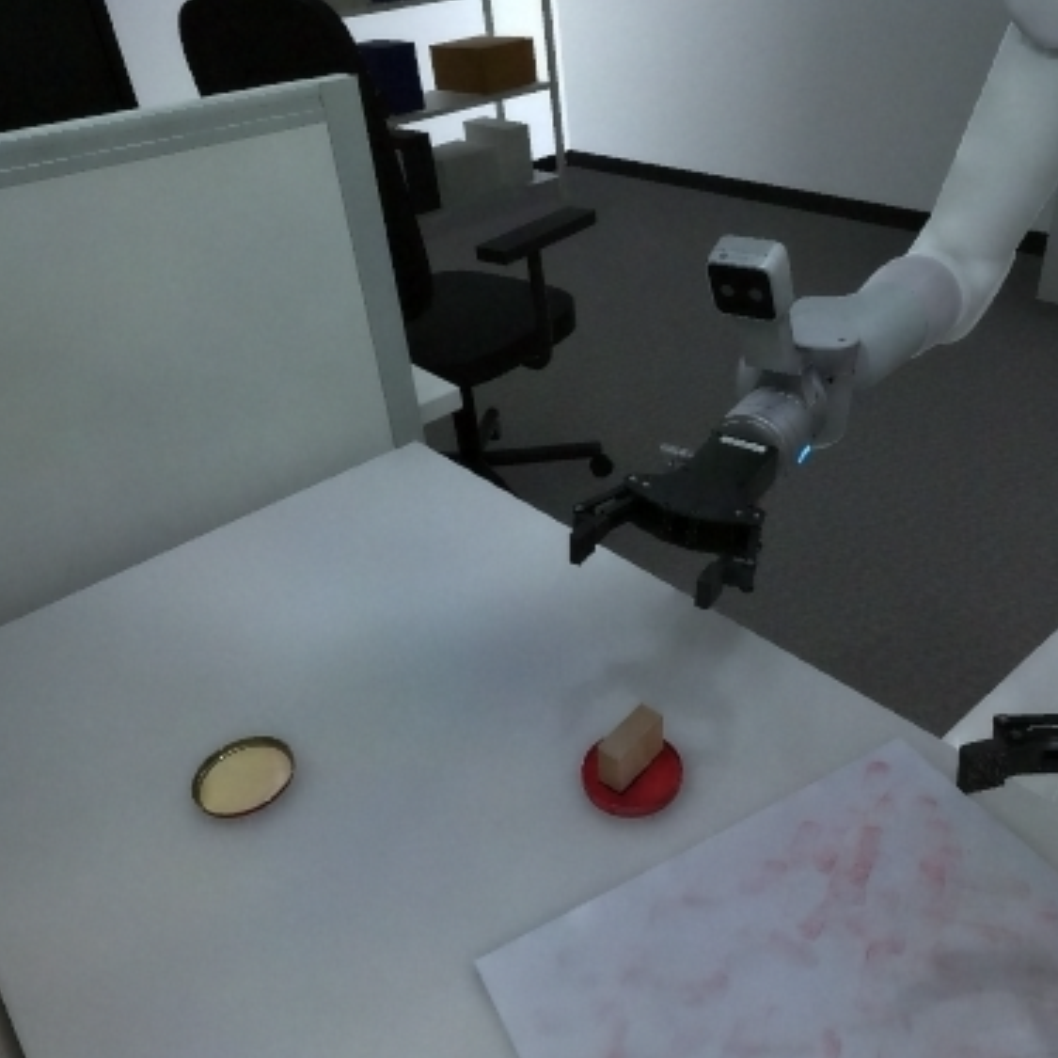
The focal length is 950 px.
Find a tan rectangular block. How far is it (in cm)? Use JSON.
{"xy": [619, 754], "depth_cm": 56.1}
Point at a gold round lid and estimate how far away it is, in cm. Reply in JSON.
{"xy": [229, 785], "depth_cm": 62.2}
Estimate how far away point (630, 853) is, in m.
0.554
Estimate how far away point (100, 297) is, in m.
0.738
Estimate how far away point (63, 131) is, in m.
0.676
